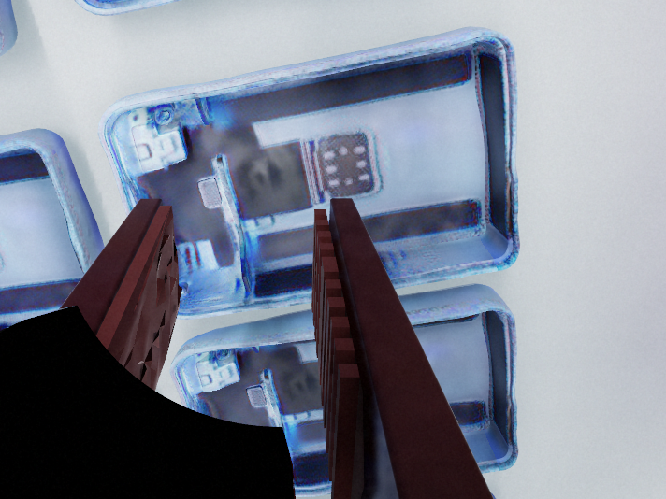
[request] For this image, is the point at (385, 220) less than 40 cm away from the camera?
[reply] Yes.
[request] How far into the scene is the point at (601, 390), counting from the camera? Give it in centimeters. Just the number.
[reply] 19.6
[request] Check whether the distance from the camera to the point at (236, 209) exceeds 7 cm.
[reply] Yes.
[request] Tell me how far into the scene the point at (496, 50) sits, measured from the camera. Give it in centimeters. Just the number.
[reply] 12.1
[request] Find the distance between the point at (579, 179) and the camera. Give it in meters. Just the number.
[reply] 0.156
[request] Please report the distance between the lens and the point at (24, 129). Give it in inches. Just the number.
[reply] 5.2
